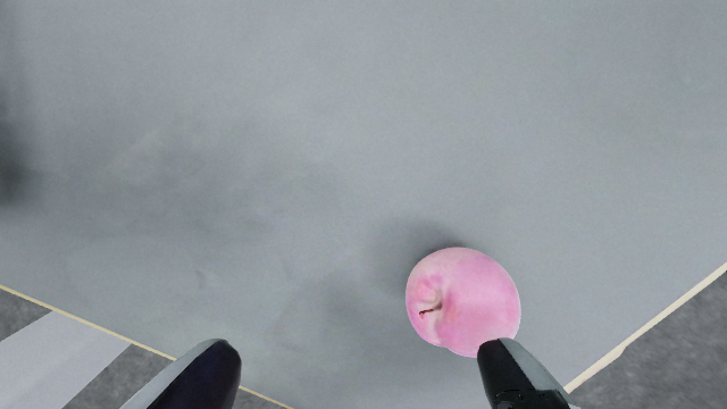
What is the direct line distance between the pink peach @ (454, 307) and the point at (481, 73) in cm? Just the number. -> 16.1
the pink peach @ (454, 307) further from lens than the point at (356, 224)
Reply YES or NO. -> NO.
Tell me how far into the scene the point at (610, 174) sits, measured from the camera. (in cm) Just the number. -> 18.8
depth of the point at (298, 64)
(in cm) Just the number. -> 16.3
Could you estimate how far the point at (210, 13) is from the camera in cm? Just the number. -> 15.4
